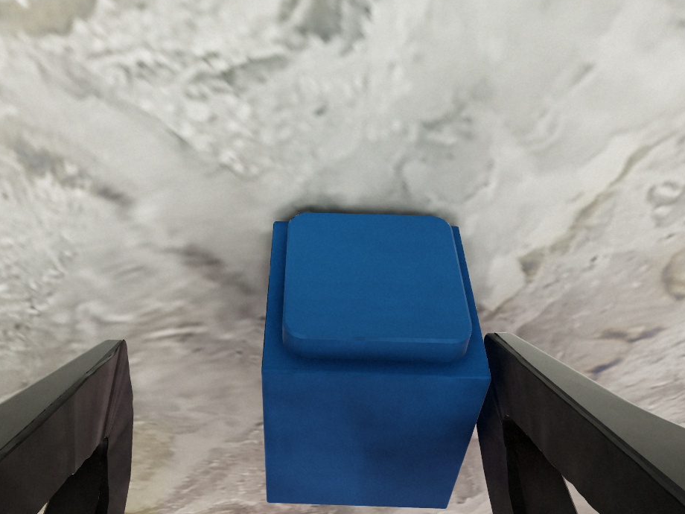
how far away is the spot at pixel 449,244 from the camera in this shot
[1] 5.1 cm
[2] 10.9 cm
2
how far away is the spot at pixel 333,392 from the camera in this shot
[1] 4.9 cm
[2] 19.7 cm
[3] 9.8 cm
3
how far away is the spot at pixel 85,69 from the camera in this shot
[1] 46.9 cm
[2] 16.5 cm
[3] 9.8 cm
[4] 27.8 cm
3
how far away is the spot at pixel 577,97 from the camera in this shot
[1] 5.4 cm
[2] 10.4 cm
2
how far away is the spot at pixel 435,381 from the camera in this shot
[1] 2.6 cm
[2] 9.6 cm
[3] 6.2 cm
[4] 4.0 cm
2
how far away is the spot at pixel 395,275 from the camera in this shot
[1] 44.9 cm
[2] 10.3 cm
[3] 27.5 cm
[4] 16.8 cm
2
